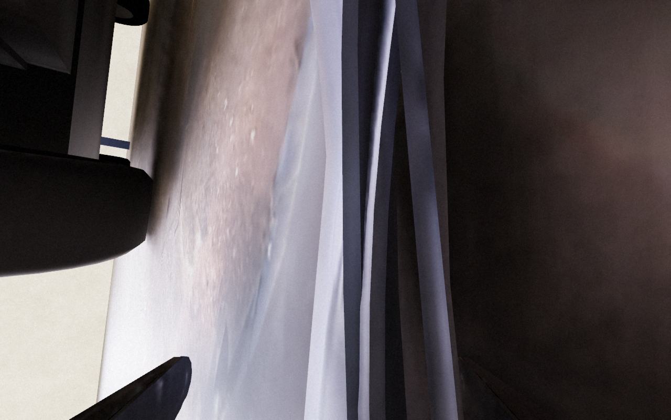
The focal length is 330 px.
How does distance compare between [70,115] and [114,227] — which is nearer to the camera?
[114,227]

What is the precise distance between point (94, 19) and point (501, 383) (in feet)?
5.801

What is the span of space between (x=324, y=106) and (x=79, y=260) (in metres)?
0.656

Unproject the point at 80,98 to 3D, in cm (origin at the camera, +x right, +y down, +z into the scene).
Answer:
(-91.5, -40.0, 119.8)

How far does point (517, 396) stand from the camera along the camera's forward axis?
0.162ft

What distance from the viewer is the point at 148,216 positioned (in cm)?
77.8

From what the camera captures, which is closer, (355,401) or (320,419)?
(355,401)

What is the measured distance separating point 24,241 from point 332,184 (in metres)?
0.620

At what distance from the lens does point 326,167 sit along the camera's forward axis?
11.0cm

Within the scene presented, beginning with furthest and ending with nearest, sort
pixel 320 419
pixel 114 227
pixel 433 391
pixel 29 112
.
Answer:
1. pixel 29 112
2. pixel 114 227
3. pixel 320 419
4. pixel 433 391

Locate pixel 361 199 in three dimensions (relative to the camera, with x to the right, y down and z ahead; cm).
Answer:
(0.4, -0.2, 5.1)

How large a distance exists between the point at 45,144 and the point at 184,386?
1.313m

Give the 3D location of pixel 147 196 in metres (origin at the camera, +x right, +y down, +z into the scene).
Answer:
(-0.419, -0.030, 0.744)

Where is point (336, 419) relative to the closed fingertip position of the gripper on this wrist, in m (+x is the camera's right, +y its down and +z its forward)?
(0.003, 0.005, -0.010)

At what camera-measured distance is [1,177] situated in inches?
18.55

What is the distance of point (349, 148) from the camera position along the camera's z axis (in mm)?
53

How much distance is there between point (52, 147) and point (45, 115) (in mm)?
96

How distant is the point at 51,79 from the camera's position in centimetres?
101.1

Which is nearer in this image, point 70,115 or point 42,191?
point 42,191

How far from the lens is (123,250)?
670 mm

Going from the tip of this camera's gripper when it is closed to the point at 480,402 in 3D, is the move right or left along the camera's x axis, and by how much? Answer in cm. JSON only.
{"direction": "right", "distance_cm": 2.6}

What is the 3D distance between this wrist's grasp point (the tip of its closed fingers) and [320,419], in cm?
1.5

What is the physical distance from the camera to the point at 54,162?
0.535m

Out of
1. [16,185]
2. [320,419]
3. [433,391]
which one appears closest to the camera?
[433,391]

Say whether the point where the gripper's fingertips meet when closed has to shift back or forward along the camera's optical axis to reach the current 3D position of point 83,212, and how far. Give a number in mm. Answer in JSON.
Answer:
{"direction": "forward", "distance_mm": 499}

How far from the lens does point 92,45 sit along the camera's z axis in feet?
4.408

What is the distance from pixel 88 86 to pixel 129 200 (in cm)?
105.0
